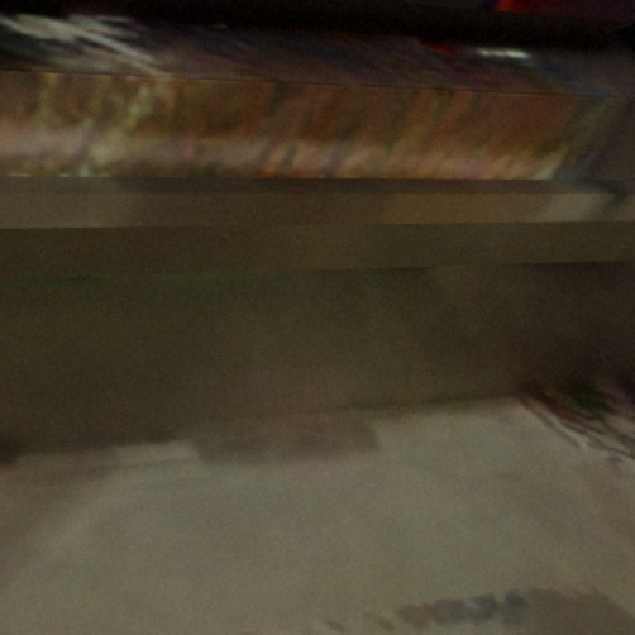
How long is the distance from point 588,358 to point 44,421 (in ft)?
1.953

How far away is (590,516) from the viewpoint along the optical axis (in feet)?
2.762

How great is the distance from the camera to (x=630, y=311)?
1.081 meters

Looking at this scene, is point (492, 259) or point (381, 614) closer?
point (381, 614)

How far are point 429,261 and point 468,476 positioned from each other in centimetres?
29.5

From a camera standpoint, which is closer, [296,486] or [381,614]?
[381,614]

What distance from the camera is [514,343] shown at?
3.240 feet

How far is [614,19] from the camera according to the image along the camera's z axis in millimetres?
365

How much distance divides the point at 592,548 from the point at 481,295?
1.071 ft

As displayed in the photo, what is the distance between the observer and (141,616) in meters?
0.662

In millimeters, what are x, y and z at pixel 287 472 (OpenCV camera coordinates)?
(-27, 139, 789)

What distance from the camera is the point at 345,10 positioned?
33.5 cm

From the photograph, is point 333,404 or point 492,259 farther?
point 492,259

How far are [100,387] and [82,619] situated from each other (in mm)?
223

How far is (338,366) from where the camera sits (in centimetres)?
89.6

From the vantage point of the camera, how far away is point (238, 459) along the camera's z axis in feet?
2.574

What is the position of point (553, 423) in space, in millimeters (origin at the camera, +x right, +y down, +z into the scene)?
(242, 109, 916)

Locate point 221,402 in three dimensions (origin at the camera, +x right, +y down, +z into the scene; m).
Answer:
(-0.090, 0.081, 0.825)

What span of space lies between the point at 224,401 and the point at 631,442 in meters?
0.427

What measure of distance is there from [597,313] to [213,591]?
0.600 metres

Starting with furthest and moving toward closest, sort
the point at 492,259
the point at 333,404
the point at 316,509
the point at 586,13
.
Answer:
the point at 492,259
the point at 333,404
the point at 316,509
the point at 586,13

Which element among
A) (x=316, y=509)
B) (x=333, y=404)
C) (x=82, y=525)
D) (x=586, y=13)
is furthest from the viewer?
(x=333, y=404)

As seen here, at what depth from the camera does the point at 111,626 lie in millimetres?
650
